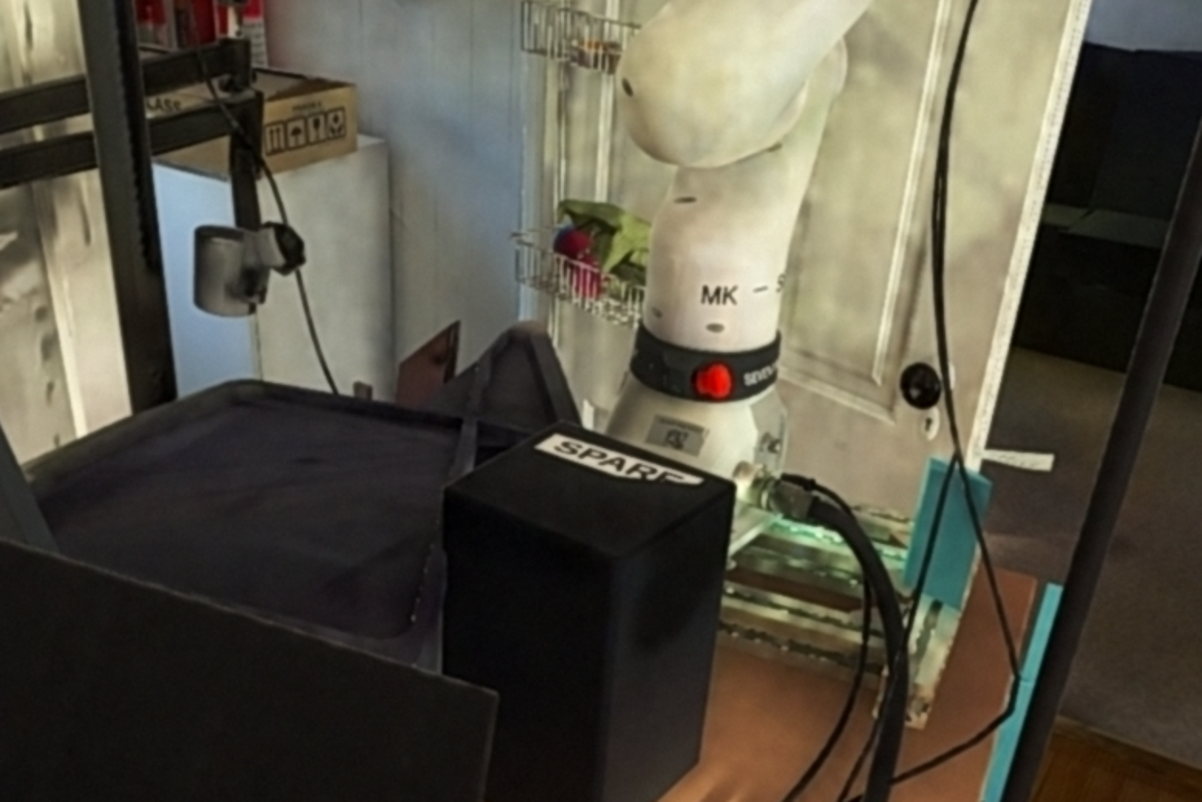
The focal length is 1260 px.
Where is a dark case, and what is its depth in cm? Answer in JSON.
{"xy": [620, 606], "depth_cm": 67.6}
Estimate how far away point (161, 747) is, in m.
0.42
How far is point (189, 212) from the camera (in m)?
2.15
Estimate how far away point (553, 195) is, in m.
1.85
